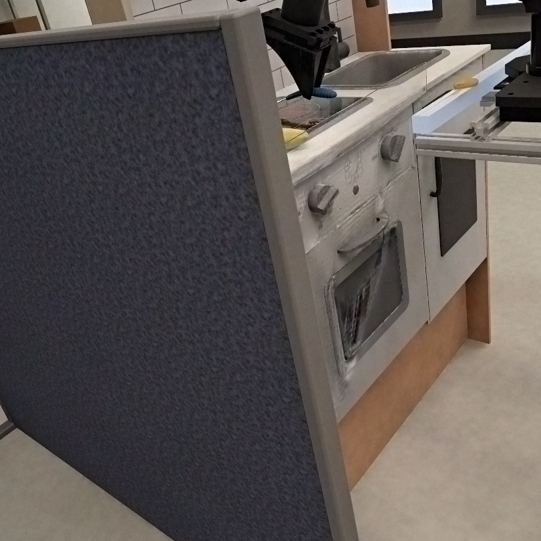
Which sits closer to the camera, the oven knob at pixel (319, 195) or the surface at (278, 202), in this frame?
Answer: The surface at (278, 202)
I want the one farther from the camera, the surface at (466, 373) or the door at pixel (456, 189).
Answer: The surface at (466, 373)
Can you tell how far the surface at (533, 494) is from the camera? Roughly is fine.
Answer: ~42 inches
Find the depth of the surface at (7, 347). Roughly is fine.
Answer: ~47 inches
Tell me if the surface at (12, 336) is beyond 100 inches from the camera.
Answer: No
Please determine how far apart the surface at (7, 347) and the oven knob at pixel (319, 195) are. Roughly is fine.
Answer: ~30 inches
